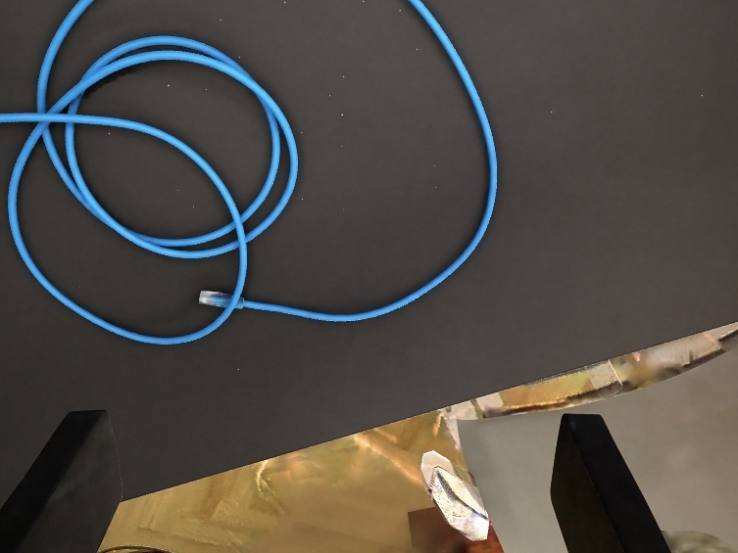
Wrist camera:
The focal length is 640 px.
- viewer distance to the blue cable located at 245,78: 48.4 cm
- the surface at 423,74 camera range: 51.1 cm
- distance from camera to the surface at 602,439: 11.4 cm
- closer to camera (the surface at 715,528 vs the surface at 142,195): the surface at 142,195
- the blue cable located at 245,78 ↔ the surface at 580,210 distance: 31.2 cm
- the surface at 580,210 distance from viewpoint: 58.1 cm
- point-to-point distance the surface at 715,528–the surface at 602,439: 86.3 cm
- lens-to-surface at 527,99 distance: 52.6 cm
